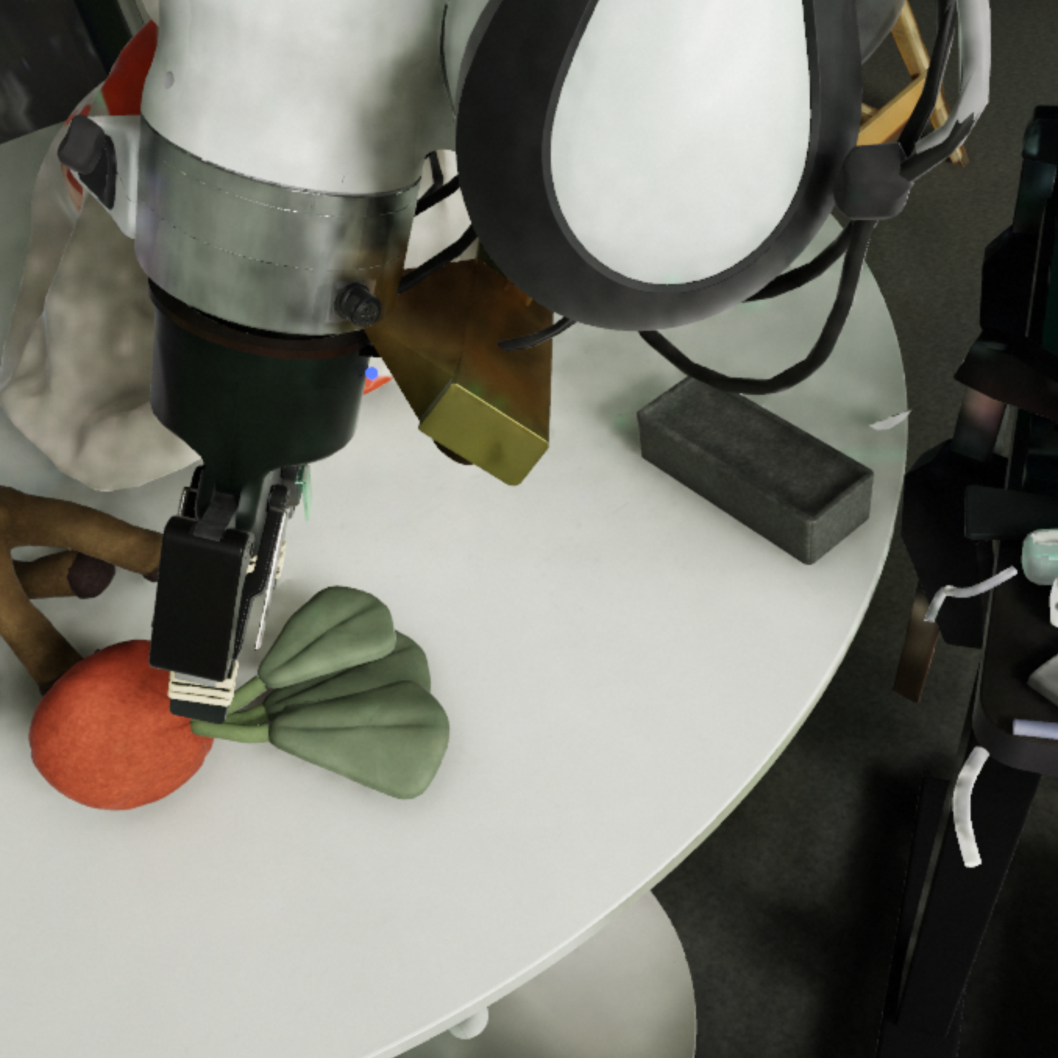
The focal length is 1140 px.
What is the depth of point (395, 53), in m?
0.32
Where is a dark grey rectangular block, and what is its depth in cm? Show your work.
Pixel: (773, 486)
Opposite edges: (655, 399), (856, 528)
Apparent size = √((856 − 655)² + (528 − 399)²) = 239 px
Actual size ≈ 13.0 cm
Depth = focal length × actual size / apparent size = 1140 × 13.0 / 239 = 62.0 cm
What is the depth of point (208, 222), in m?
0.34
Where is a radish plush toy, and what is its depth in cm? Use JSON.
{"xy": [347, 718], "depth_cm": 52.1}
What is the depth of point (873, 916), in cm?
157.0
